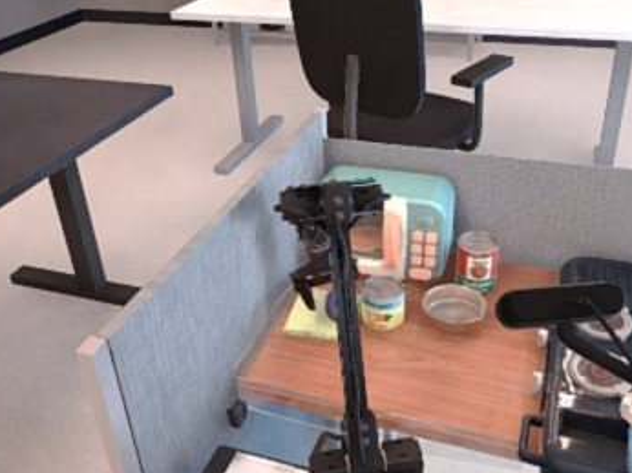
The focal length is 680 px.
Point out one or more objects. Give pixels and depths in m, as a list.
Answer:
- saucepan [461, 318]: 1.046 m
- tomato sauce can [479, 258]: 1.058 m

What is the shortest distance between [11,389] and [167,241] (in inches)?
32.14

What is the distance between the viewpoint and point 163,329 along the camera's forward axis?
0.771 m

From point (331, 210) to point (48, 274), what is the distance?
1.997 meters

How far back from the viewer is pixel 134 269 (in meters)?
2.450

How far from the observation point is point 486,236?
1.102 meters

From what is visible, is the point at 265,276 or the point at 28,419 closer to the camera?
the point at 265,276

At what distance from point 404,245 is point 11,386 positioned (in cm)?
139.3

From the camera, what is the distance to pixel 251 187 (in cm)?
93.7

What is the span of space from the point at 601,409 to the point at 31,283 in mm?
2042

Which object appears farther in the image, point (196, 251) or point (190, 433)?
point (190, 433)

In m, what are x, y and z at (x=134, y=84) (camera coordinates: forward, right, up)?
(1.930, -0.515, 0.431)

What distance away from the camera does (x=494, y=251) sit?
3.471 ft

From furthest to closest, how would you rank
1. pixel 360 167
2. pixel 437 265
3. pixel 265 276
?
pixel 360 167, pixel 437 265, pixel 265 276

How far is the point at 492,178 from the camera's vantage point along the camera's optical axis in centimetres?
110.6

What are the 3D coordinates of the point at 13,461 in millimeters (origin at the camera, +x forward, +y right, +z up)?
(1740, -756, -561)

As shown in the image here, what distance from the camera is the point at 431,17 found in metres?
2.410

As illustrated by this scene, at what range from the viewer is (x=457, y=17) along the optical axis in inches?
94.22
